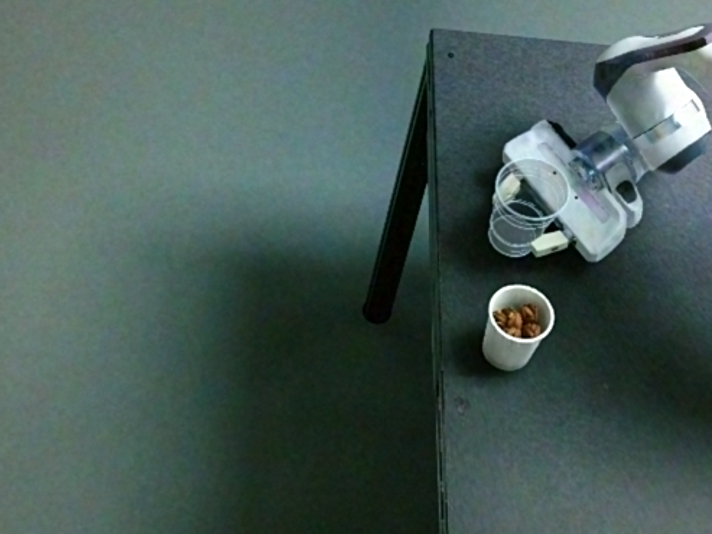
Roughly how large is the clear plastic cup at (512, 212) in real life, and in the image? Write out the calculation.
Actual size ≈ 13.5 cm
Endpoints: (491, 240), (552, 164)
Size in pixels = sqrt((552 - 491)^2 + (240 - 164)^2) = 97 px
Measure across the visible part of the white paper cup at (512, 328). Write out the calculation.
Actual size ≈ 11.5 cm
Endpoints: (494, 366), (533, 288)
Size in pixels = sqrt((533 - 494)^2 + (366 - 288)^2) = 87 px
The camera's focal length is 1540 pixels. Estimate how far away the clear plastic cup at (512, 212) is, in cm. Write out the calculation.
Distance from the camera = focal length * actual size / size in pixels = 1540 * 13.5 / 97 = 214.3 cm
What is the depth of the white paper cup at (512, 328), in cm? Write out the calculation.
Distance from the camera = focal length * actual size / size in pixels = 1540 * 11.5 / 87 = 203.6 cm
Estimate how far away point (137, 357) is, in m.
2.784
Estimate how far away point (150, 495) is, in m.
2.647
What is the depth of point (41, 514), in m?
2.596
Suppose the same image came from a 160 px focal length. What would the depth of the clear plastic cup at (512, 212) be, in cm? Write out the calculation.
Distance from the camera = focal length * actual size / size in pixels = 160 * 13.5 / 97 = 22.3 cm
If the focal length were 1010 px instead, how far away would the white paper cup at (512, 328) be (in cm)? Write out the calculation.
Distance from the camera = focal length * actual size / size in pixels = 1010 * 11.5 / 87 = 133.5 cm
